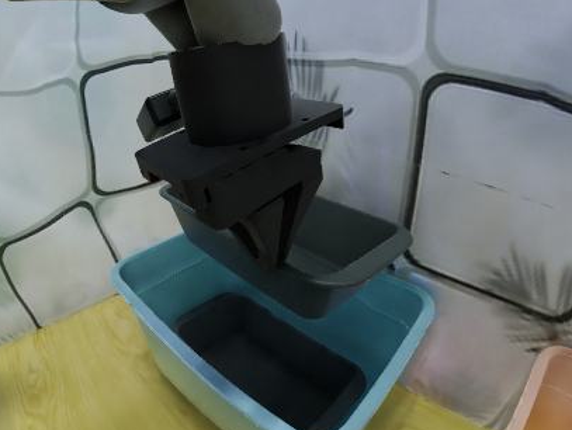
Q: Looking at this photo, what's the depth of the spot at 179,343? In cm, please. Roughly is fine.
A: Approximately 25cm
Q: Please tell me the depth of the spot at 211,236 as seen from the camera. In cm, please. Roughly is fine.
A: Approximately 28cm
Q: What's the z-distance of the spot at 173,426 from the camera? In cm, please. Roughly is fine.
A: Approximately 32cm
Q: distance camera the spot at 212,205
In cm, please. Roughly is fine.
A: Approximately 13cm
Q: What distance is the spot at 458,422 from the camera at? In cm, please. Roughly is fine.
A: Approximately 31cm
